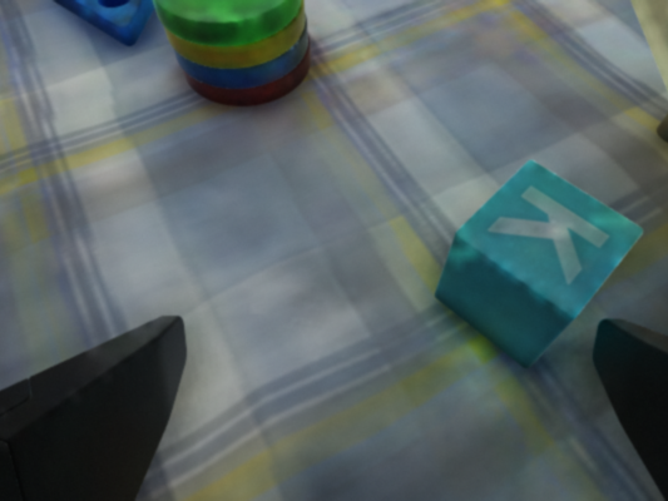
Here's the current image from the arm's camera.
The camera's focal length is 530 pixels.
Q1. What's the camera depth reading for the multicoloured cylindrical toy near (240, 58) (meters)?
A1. 0.156

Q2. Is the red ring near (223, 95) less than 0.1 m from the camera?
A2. No.

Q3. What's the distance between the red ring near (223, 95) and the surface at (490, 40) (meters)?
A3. 0.098

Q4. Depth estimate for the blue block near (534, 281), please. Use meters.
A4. 0.105

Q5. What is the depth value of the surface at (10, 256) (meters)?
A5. 0.144

